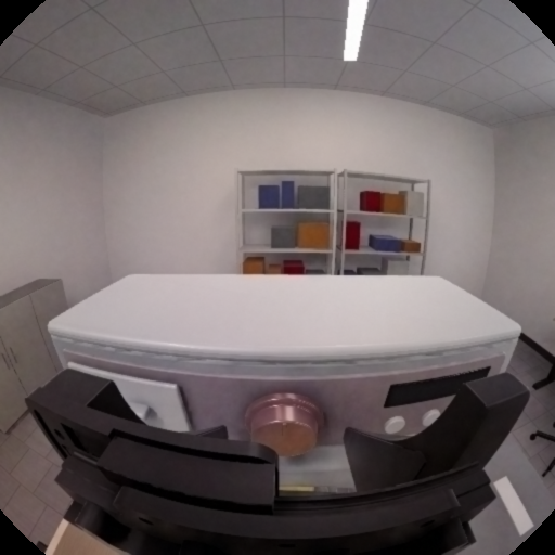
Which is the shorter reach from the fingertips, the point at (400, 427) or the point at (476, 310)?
point at (400, 427)
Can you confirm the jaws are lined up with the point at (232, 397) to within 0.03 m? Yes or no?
No.
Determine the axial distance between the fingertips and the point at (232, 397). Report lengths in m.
0.008
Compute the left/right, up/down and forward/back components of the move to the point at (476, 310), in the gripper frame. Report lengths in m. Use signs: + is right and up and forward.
(0.158, 0.062, 0.048)
